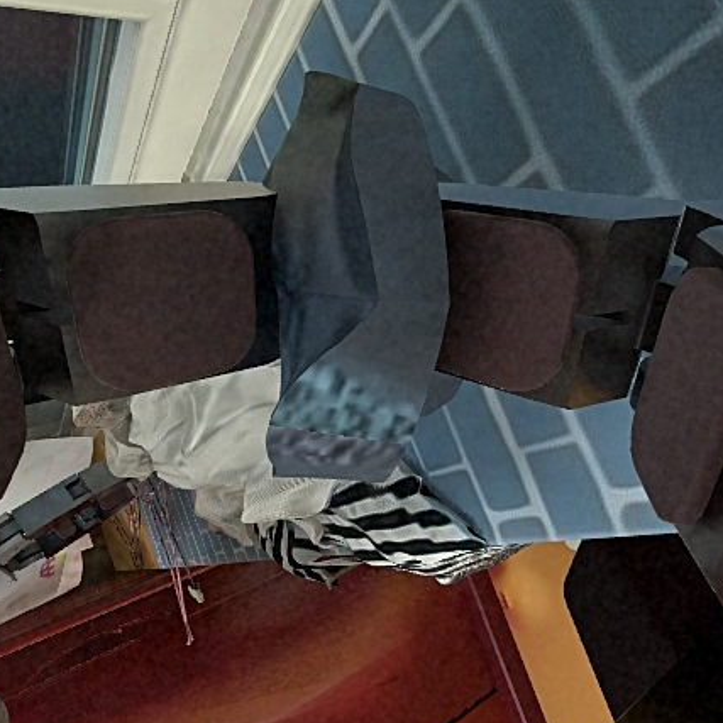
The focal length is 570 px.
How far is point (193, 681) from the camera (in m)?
1.135
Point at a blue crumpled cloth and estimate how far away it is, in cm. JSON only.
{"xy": [390, 334], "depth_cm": 8.3}
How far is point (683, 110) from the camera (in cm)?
18.9
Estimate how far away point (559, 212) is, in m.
0.091
